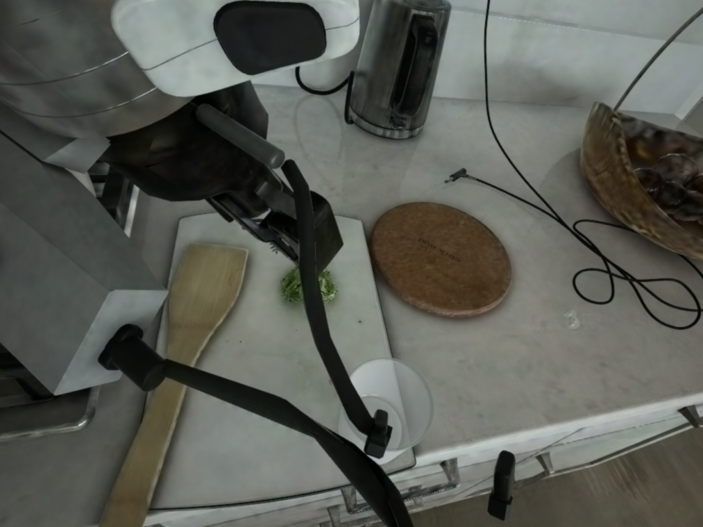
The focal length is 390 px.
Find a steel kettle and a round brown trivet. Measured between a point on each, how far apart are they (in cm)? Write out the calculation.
Steel kettle: at (400, 19), depth ≈ 52.4 cm
Round brown trivet: at (475, 266), depth ≈ 47.9 cm
Difference across the image ≈ 34.4 cm
Depth difference = 52.4 - 47.9 = 4.5 cm
Total distance = sqrt(difference across the image^2 + depth difference^2) = sqrt(34.4^2 + 4.5^2) = 34.7 cm
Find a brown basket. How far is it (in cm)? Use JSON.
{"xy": [617, 146], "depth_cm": 57.4}
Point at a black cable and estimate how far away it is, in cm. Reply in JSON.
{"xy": [605, 260], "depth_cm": 54.0}
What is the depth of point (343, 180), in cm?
55.4
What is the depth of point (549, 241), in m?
0.553
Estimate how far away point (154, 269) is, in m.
0.404
